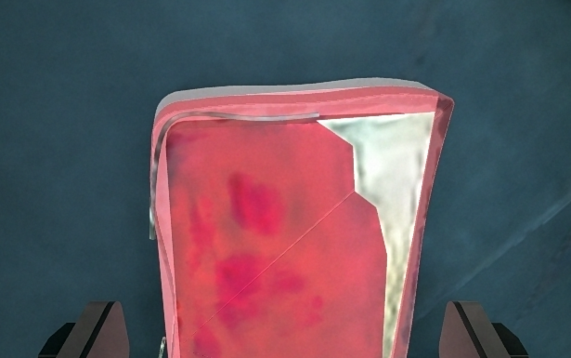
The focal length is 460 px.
the spot at pixel (20, 305) z distance from camera (mm): 151
d(the spot at pixel (20, 305), the spot at pixel (253, 33)) (mm): 116
measured depth of the spot at pixel (509, 99) (mm): 156
depth at the spot at pixel (253, 33) (mm): 130
distant one of the spot at pixel (450, 323), the spot at pixel (123, 184): spot at pixel (123, 184)
measured depth of the spot at pixel (565, 274) (mm): 198
the spot at pixel (36, 195) z-depth (mm): 137
